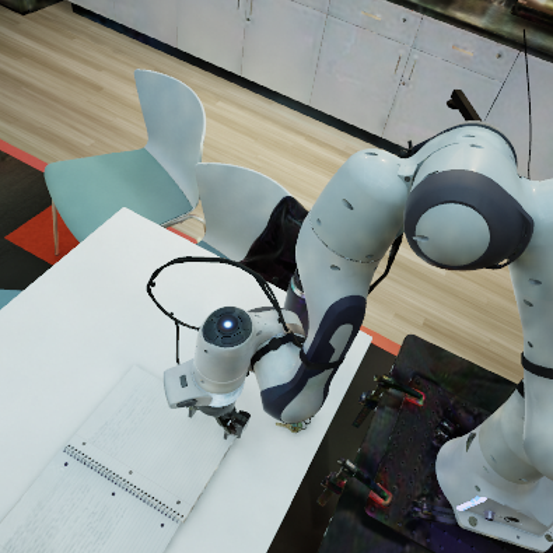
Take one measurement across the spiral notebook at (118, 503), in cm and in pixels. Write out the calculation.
True span ≈ 26.5 cm
Edge pixels: (53, 457), (169, 540)
Span in pixels = √((169 - 53)² + (540 - 457)²) = 143 px
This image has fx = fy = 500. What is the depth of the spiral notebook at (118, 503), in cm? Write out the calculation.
Depth = focal length · true span / span in pixels = 500 · 26.5 / 143 = 92.7 cm
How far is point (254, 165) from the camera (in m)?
2.725
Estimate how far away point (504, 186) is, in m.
0.478
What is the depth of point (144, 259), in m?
1.268
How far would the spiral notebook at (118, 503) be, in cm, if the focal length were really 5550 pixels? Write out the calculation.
Depth = focal length · true span / span in pixels = 5550 · 26.5 / 143 = 1028.5 cm
